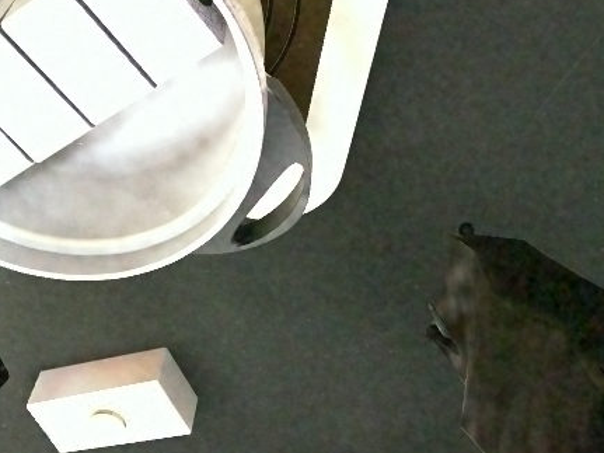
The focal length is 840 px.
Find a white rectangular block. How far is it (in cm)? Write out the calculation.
Pixel: (79, 408)
Opposite edges: (33, 417), (191, 387)
Apparent size = √((191 - 33)² + (417 - 387)²) = 161 px
Actual size ≈ 7.5 cm
Depth = focal length · actual size / apparent size = 840 · 7.5 / 161 = 39.1 cm
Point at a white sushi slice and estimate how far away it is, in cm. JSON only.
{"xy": [41, 121], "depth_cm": 22.3}
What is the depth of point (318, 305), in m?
0.353
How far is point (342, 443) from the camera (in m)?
0.400
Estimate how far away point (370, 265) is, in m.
0.337
